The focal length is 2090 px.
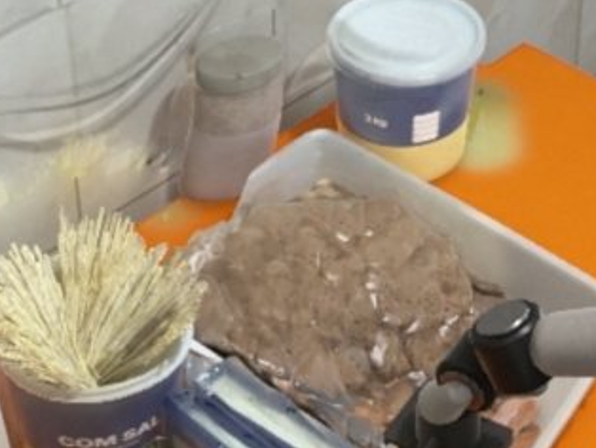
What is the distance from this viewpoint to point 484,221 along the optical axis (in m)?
2.265

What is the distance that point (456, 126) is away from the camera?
7.979ft

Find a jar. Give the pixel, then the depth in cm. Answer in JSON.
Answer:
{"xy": [228, 82], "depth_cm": 230.9}

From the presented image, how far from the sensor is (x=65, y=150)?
2.312 m

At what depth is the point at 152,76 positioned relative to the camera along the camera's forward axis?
2364mm

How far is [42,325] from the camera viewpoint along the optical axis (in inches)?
79.88

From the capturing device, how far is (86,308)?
207.1 centimetres

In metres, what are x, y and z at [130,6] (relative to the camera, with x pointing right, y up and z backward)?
(-0.182, 0.236, -2.281)

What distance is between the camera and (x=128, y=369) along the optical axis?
203.4cm

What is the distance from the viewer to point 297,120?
2.609 meters

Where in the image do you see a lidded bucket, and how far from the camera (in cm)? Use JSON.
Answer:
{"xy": [418, 95], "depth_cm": 236.1}

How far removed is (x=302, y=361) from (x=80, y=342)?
22.3 centimetres

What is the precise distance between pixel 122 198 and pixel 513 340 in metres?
0.832

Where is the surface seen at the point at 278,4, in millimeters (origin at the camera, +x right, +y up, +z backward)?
(-24, 259, -2473)
